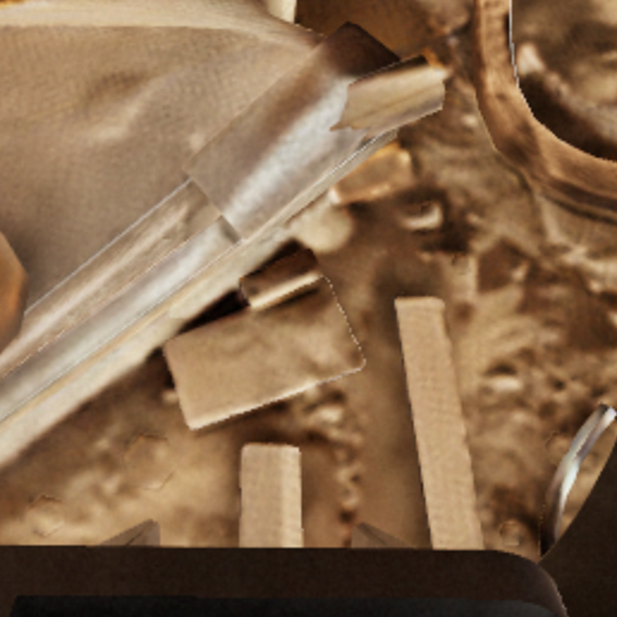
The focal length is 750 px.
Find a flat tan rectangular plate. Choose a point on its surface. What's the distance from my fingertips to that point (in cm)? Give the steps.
Where the fingertips would meet: pixel (256, 539), depth ≈ 15.4 cm
Flat tan rectangular plate: pixel (261, 343), depth ≈ 20.9 cm
Forward = object depth - fingertip depth = 20.9 - 15.4 = 5.5 cm
Right of the fingertips ≈ 0.2 cm
Down from the fingertips ≈ -3.1 cm
Distance = √(forward² + right² + down²) = √(5.5² + 0.2² + (-3.1)²) = 6.3 cm
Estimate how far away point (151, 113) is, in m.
0.164
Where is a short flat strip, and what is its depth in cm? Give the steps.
Location: (259, 527)
Edge pixels: (239, 495), (300, 495)
Size in the image = 300 - 239 = 61 px
Physical size ≈ 1.6 cm
Depth = focal length · physical size / size in the image = 750 · 1.6 / 61 = 19.7 cm
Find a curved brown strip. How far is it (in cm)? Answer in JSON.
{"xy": [575, 173], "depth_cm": 21.9}
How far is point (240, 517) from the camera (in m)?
0.194
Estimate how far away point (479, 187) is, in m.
0.229
